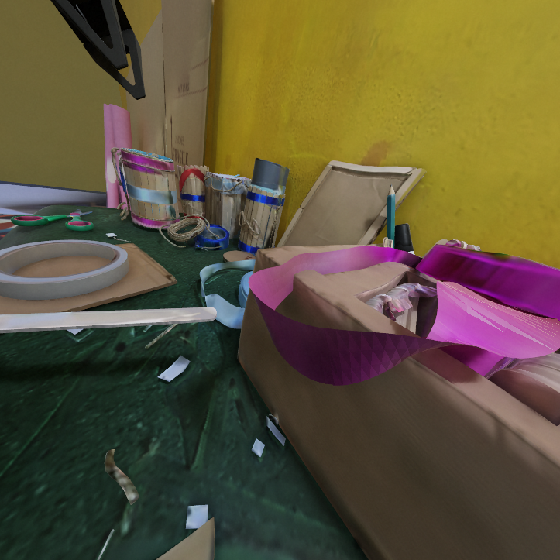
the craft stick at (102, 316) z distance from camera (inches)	3.3
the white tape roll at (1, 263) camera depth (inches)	5.8
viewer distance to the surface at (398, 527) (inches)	2.5
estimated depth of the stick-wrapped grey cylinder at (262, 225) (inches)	12.5
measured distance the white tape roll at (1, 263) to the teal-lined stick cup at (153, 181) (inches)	8.5
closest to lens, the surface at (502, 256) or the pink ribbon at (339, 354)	pink ribbon at (339, 354)
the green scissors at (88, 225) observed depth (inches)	10.8
